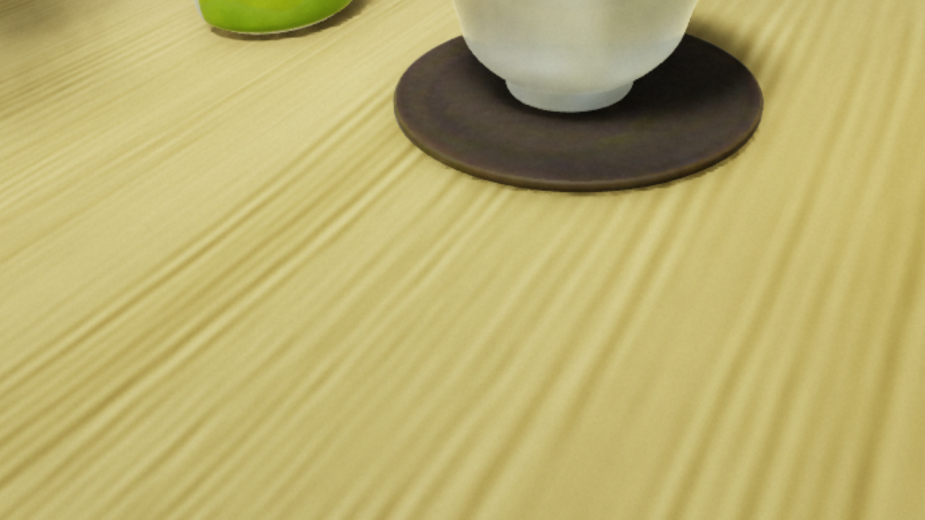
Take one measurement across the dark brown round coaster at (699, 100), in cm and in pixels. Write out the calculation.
True size ≈ 9.5 cm
Edges: (394, 115), (762, 110)
Size in pixels = √((762 - 394)² + (115 - 110)²) = 368 px
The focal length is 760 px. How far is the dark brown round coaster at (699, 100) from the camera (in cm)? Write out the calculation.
Depth = focal length · true size / size in pixels = 760 · 9.5 / 368 = 19.6 cm
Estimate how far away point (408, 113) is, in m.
0.212
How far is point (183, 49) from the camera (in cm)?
27.9
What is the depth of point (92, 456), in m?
0.129
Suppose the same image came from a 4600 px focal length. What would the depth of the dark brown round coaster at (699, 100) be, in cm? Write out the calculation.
Depth = focal length · true size / size in pixels = 4600 · 9.5 / 368 = 118.8 cm
